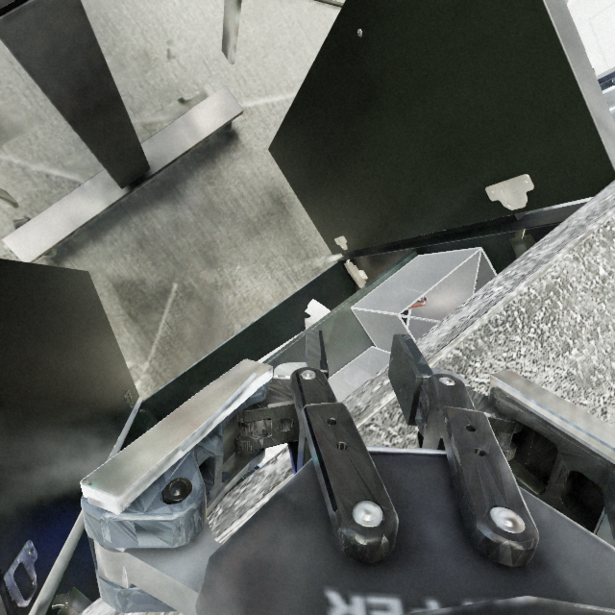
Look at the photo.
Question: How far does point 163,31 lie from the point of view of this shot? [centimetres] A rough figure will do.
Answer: 97 centimetres

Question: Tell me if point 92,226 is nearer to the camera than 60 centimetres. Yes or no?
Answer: no

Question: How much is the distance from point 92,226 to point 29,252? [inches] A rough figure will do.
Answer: 6 inches

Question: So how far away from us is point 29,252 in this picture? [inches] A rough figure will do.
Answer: 33 inches

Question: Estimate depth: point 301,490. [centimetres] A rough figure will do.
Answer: 8 centimetres

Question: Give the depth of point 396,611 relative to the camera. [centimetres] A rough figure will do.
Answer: 6 centimetres

